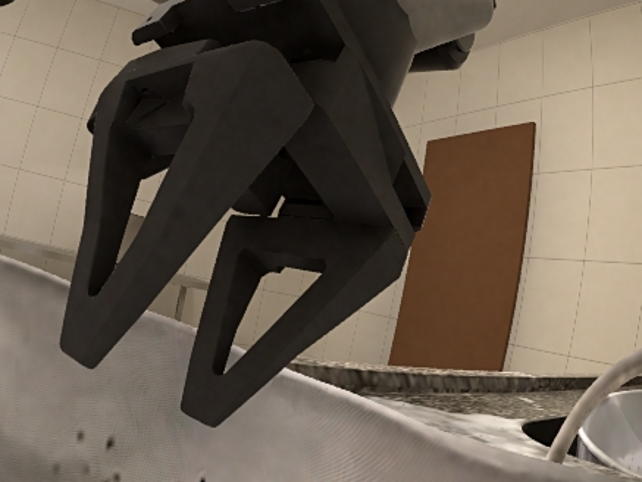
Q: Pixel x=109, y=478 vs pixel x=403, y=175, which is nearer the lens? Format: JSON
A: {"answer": "pixel x=403, y=175"}
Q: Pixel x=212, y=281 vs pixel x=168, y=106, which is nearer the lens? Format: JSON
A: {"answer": "pixel x=168, y=106"}
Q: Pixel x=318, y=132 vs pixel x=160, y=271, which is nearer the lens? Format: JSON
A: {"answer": "pixel x=160, y=271"}
